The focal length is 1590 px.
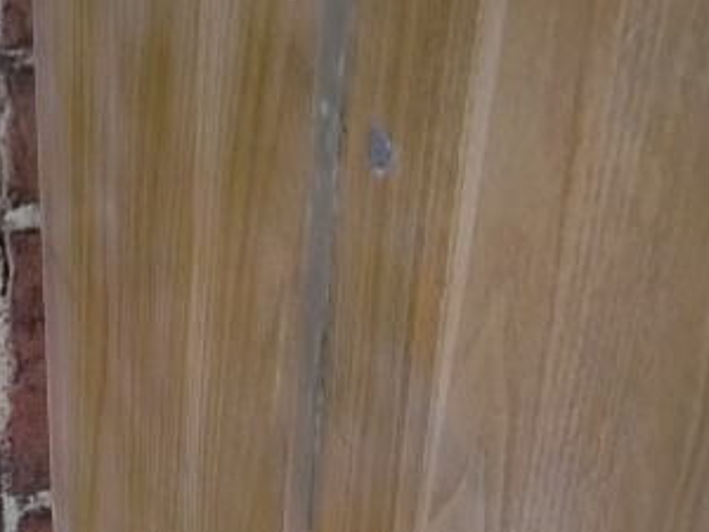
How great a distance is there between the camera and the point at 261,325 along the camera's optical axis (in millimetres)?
617

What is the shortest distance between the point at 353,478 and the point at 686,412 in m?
0.201

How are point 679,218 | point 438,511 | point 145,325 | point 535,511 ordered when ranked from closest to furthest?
point 679,218 < point 535,511 < point 438,511 < point 145,325

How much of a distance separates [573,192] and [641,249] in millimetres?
29

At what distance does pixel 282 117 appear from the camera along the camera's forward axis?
1.837 ft

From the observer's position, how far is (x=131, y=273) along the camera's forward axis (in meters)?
0.726

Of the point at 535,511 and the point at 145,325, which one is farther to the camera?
the point at 145,325

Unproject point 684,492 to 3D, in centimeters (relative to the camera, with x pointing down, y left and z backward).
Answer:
(6.0, -8.7, -41.0)

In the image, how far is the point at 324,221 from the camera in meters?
0.550

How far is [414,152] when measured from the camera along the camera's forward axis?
0.488 m

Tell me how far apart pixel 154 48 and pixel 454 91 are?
0.214 metres

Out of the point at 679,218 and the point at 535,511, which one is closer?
the point at 679,218

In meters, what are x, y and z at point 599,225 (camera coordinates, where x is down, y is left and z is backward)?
(-0.011, -0.065, -0.416)

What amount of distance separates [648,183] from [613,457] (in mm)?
84

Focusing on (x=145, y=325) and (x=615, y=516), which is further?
(x=145, y=325)

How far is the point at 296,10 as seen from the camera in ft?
1.748

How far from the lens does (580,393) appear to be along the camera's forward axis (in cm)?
44.1

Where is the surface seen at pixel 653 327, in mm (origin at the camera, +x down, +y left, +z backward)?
(16, -77, -406)

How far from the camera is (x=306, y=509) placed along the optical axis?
0.622 meters

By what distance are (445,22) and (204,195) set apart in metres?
0.201

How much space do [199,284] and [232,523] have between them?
11.0 cm

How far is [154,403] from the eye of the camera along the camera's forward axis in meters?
0.741

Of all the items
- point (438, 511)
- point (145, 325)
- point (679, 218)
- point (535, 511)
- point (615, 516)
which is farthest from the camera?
point (145, 325)
